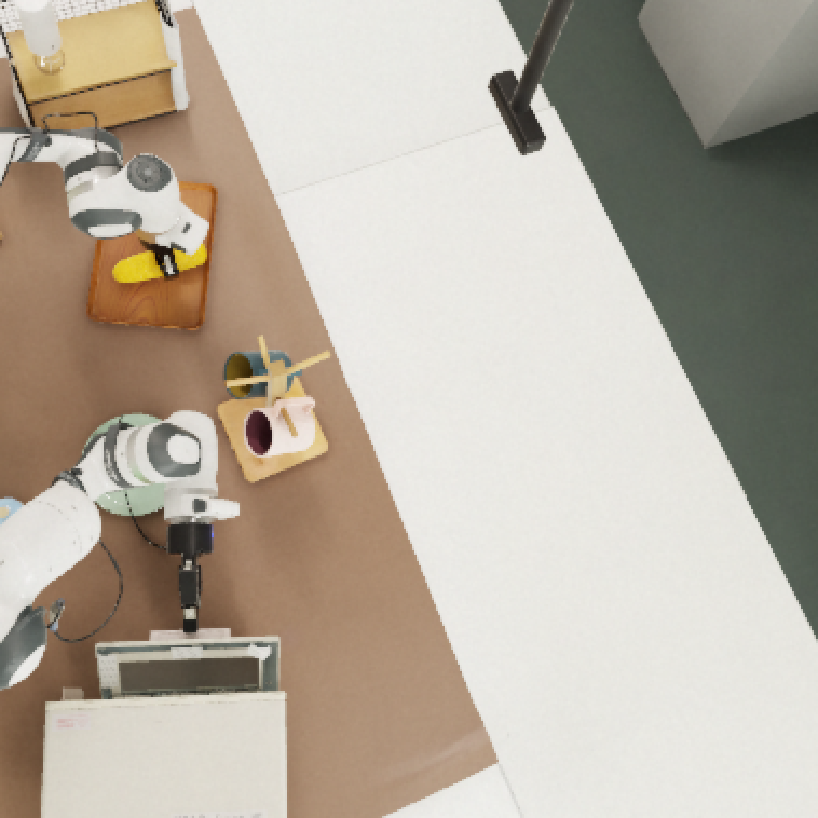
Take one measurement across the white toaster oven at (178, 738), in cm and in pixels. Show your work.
True size ≈ 35.5 cm
Edge pixels: (43, 744), (284, 735)
Apparent size = √((284 − 43)² + (744 − 735)²) = 241 px
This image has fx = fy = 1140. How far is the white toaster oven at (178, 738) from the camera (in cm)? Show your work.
Depth = focal length × true size ÷ apparent size = 1140 × 35.5 ÷ 241 = 167.9 cm
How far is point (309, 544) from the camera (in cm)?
204.0
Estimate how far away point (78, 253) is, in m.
2.166
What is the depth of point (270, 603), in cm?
199.9
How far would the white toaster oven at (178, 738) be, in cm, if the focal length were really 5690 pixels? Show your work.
Depth = focal length × true size ÷ apparent size = 5690 × 35.5 ÷ 241 = 838.2 cm
